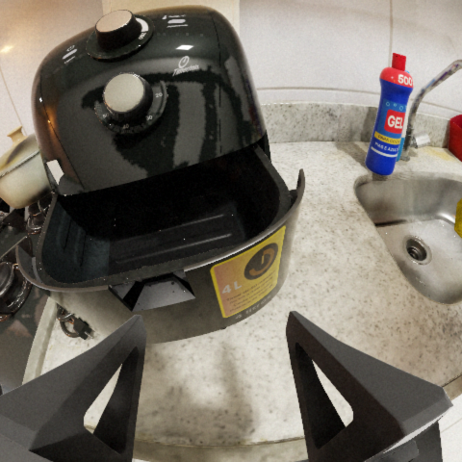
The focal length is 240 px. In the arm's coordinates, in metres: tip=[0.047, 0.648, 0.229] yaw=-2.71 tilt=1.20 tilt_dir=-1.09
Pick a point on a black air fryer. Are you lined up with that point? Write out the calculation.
Black air fryer: pixel (194, 89)
Where the gripper would land, going straight down: (233, 373)
Gap right in the image ~ -0.004 m
Gap up in the image ~ 0.148 m
Image right, in the arm's axes = (cos(yaw), sin(yaw)) = (cos(-2.71), sin(-2.71)) = (-0.908, -0.418)
Image up, in the arm's axes = (-sin(yaw), cos(yaw)) = (0.418, -0.908)
Move = gap right * image right + gap up * image up = -0.004 * (-0.908, -0.418) + 0.148 * (0.418, -0.908) = (0.065, -0.133) m
New position = tip + move = (0.047, 0.648) + (0.065, -0.133) = (0.112, 0.515) m
Distance to move = sqrt(0.065**2 + (-0.133)**2) = 0.148 m
Lined up (within 0.02 m)? 0.148 >= 0.02, so no
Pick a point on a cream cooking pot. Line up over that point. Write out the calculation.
Cream cooking pot: pixel (21, 186)
Where the gripper would land, going straight down: (233, 373)
Gap right in the image ~ -0.346 m
Gap up in the image ~ 0.246 m
Image right, in the arm's axes = (cos(yaw), sin(yaw)) = (cos(-2.71), sin(-2.71)) = (-0.908, -0.418)
Image up, in the arm's axes = (-sin(yaw), cos(yaw)) = (0.418, -0.908)
Move = gap right * image right + gap up * image up = -0.346 * (-0.908, -0.418) + 0.246 * (0.418, -0.908) = (0.417, -0.079) m
New position = tip + move = (0.047, 0.648) + (0.417, -0.079) = (0.464, 0.569) m
Distance to move = sqrt(0.417**2 + (-0.079)**2) = 0.424 m
Lined up to begin with (within 0.02 m)? 0.424 >= 0.02, so no
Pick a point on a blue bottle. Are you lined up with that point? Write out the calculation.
Blue bottle: pixel (378, 162)
Where the gripper would land, going straight down: (233, 373)
Gap right in the image ~ 0.303 m
Gap up in the image ~ 0.299 m
Image right, in the arm's axes = (cos(yaw), sin(yaw)) = (cos(-2.71), sin(-2.71)) = (-0.908, -0.418)
Image up, in the arm's axes = (-sin(yaw), cos(yaw)) = (0.418, -0.908)
Move = gap right * image right + gap up * image up = 0.303 * (-0.908, -0.418) + 0.299 * (0.418, -0.908) = (-0.150, -0.398) m
New position = tip + move = (0.047, 0.648) + (-0.150, -0.398) = (-0.103, 0.250) m
Distance to move = sqrt((-0.150)**2 + (-0.398)**2) = 0.425 m
Lined up (within 0.02 m)? 0.425 >= 0.02, so no
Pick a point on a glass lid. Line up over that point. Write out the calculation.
Glass lid: pixel (30, 145)
Where the gripper would land, going straight down: (233, 373)
Gap right in the image ~ -0.324 m
Gap up in the image ~ 0.294 m
Image right, in the arm's axes = (cos(yaw), sin(yaw)) = (cos(-2.71), sin(-2.71)) = (-0.908, -0.418)
Image up, in the arm's axes = (-sin(yaw), cos(yaw)) = (0.418, -0.908)
Move = gap right * image right + gap up * image up = -0.324 * (-0.908, -0.418) + 0.294 * (0.418, -0.908) = (0.417, -0.132) m
New position = tip + move = (0.047, 0.648) + (0.417, -0.132) = (0.464, 0.516) m
Distance to move = sqrt(0.417**2 + (-0.132)**2) = 0.437 m
Lined up to begin with (within 0.02 m)? 0.437 >= 0.02, so no
